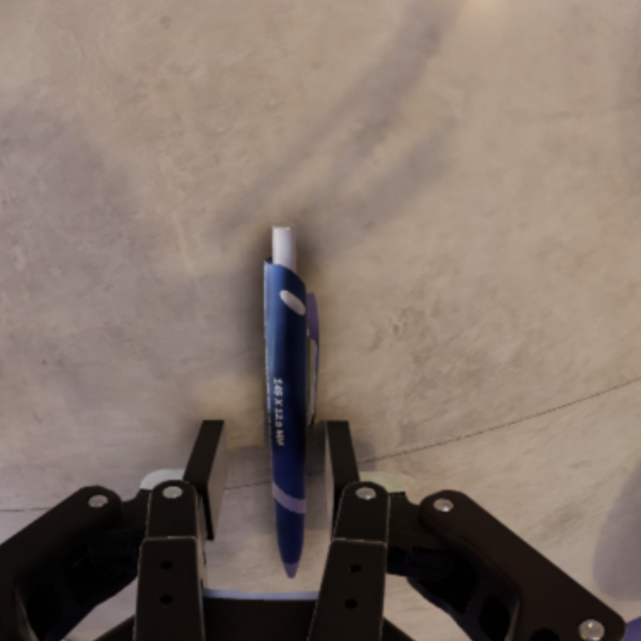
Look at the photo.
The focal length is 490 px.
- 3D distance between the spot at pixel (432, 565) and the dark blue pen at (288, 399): 6 cm
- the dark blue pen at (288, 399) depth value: 14 cm
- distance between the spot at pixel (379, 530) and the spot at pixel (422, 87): 11 cm
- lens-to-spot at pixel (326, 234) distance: 13 cm
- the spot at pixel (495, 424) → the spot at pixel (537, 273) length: 6 cm
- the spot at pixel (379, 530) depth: 10 cm
